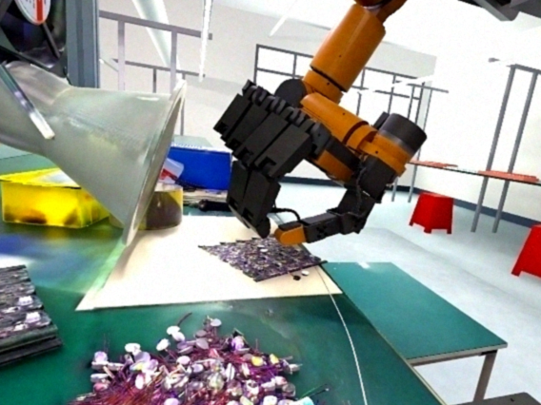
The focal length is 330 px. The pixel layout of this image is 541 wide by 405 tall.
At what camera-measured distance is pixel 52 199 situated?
426mm

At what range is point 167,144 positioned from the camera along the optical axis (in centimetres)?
42.2

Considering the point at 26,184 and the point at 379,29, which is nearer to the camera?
the point at 26,184

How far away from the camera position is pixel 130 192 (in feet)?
0.905

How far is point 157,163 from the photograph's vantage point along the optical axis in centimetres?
42.5

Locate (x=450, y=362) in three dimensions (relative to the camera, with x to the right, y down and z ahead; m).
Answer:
(0.839, 0.745, 1.410)

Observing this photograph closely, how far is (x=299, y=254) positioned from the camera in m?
0.396

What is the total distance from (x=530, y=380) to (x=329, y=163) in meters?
1.683

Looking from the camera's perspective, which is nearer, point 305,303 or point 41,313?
point 41,313

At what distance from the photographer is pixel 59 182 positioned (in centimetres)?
48.5

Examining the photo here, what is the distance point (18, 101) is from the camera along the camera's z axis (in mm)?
281

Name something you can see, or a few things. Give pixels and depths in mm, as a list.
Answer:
- yellow plastic bin [25, 203]: 428 mm
- translucent fume extractor [13, 111]: 285 mm

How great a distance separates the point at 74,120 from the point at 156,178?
143 millimetres

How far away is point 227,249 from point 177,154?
1.074ft

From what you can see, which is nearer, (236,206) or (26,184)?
(236,206)

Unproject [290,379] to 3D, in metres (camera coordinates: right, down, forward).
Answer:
(0.013, 0.107, 0.191)

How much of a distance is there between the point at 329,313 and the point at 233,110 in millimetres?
235

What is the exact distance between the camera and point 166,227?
45.9cm
